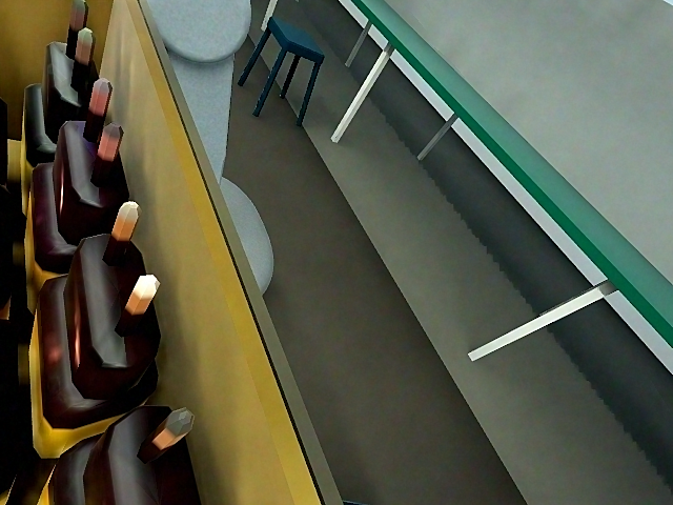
Depth check: is pixel (291,163) in front of the standing charger near (111,290) from the camera's point of view?
No.
Between pixel (145,450) and pixel (176,290), which is further from where the shot was taken?
Pixel (176,290).
Distance of pixel (264,154) from the lens? No need to be exact.
179 cm.
Pixel (115,307) is how far from the camera? No need to be exact.
7 cm.
How far off is pixel (120,108) from whoever took this picture? No need to be exact.
11 cm.
Give the depth of pixel (141,426) relative to the camera. No need to be exact.
6 cm.
